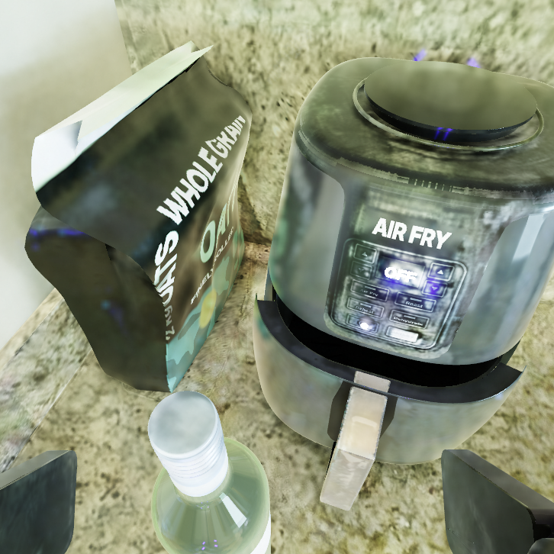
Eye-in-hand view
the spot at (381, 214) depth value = 286 millimeters
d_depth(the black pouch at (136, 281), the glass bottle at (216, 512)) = 181 millimeters
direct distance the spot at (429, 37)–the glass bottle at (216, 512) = 461 millimeters
